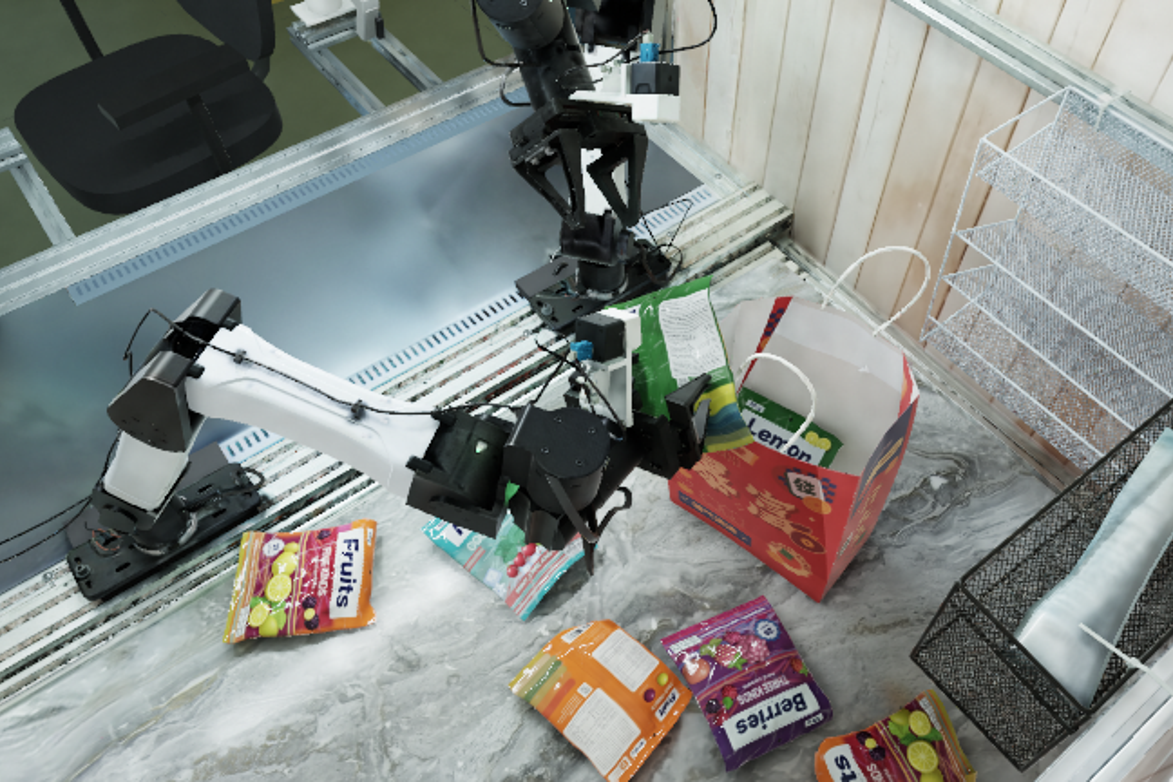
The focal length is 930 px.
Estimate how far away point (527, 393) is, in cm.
121.1
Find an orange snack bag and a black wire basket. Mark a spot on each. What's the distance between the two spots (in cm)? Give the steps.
Orange snack bag: pixel (641, 694), depth ~ 93.8 cm
Black wire basket: pixel (1067, 730), depth ~ 59.9 cm
Gap in the image plane ~ 29.2 cm
Depth gap = 93.8 - 59.9 = 33.9 cm
Distance = sqrt(gap in the image plane**2 + depth gap**2) = sqrt(29.2**2 + 33.9**2) = 44.7 cm
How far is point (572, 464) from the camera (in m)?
0.652
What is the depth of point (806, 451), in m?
1.003
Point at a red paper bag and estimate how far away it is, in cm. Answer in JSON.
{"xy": [755, 480], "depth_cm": 89.5}
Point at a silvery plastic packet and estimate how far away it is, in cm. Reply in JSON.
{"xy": [1148, 529], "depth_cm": 67.5}
